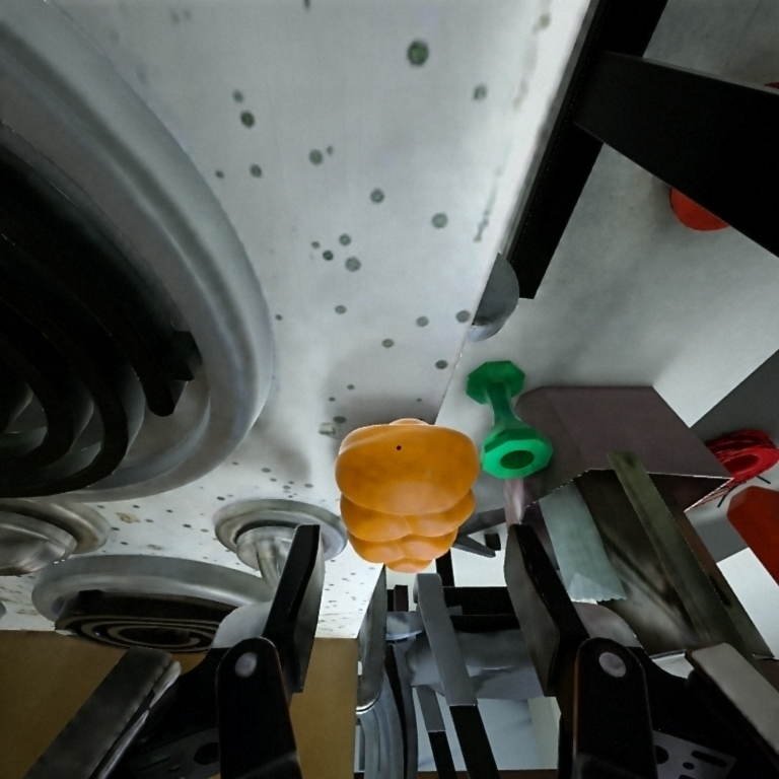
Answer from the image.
Query: Tell me the sideways offset of pixel (771, 521) relative to the end effector.
Result: right: 19.8 cm
Query: Does pixel (150, 508) lie on the left-hand or right-hand side of the gripper?
Result: left
Query: Give the up/down error between the gripper's forward axis and pixel (131, 546), measured in the wrist camera view.
Result: down: 3.7 cm
Query: lateral delta fingertips to pixel (131, 546)
Result: left: 12.2 cm
